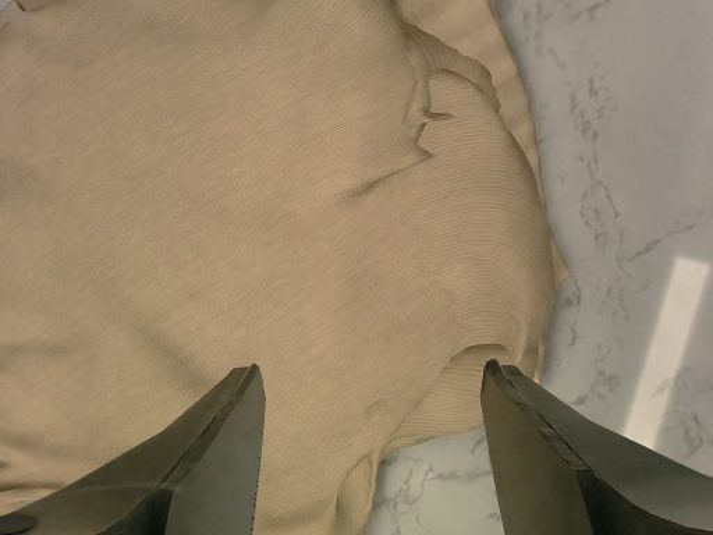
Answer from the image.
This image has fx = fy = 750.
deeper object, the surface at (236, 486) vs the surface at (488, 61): surface at (488, 61)
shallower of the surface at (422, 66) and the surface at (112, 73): surface at (422, 66)
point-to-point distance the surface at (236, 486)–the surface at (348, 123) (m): 0.164
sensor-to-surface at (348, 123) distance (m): 0.260
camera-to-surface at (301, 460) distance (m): 0.282
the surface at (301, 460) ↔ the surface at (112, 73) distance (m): 0.165
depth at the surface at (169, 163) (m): 0.285
